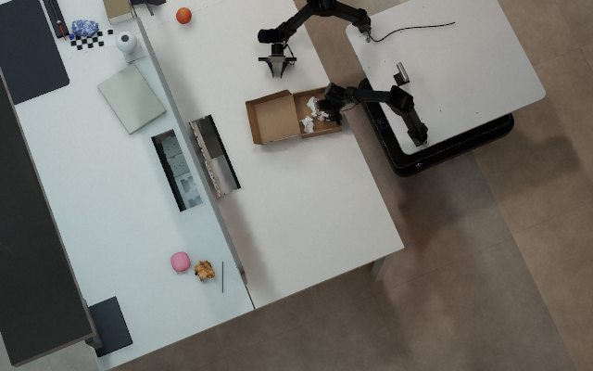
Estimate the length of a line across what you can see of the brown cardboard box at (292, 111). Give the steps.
Physical size ≈ 20.9 cm
Endpoints: (288, 90), (297, 135)
Size in pixels = √((297 − 288)² + (135 − 90)²) = 46 px
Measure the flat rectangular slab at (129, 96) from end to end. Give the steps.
Physical size ≈ 28.6 cm
Endpoints: (115, 74), (148, 124)
Size in pixels = √((148 − 115)² + (124 − 74)²) = 60 px
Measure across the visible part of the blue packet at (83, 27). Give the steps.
Physical size ≈ 12.5 cm
Endpoints: (71, 27), (99, 29)
Size in pixels = √((99 − 71)² + (29 − 27)²) = 28 px
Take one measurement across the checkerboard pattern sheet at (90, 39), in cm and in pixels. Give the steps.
Physical size ≈ 21.1 cm
Endpoints: (69, 43), (114, 36)
Size in pixels = √((114 − 69)² + (43 − 36)²) = 46 px
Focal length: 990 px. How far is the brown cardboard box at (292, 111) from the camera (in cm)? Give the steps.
Depth = focal length × physical size ÷ size in pixels = 990 × 20.9 ÷ 46 = 449.8 cm
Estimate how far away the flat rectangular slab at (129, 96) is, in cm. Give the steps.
Depth = focal length × physical size ÷ size in pixels = 990 × 28.6 ÷ 60 = 471.9 cm
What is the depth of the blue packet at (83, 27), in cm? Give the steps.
Depth = focal length × physical size ÷ size in pixels = 990 × 12.5 ÷ 28 = 442.0 cm
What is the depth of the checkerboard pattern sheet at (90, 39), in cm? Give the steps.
Depth = focal length × physical size ÷ size in pixels = 990 × 21.1 ÷ 46 = 454.1 cm
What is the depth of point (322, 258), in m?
4.30
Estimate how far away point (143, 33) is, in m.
4.21
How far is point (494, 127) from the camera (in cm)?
512.0
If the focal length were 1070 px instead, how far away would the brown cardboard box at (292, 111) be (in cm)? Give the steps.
Depth = focal length × physical size ÷ size in pixels = 1070 × 20.9 ÷ 46 = 486.2 cm
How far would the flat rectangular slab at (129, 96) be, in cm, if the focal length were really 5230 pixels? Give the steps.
Depth = focal length × physical size ÷ size in pixels = 5230 × 28.6 ÷ 60 = 2493.0 cm
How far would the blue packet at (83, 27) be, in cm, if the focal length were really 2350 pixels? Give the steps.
Depth = focal length × physical size ÷ size in pixels = 2350 × 12.5 ÷ 28 = 1049.1 cm
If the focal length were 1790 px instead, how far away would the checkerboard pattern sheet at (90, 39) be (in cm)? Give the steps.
Depth = focal length × physical size ÷ size in pixels = 1790 × 21.1 ÷ 46 = 821.1 cm
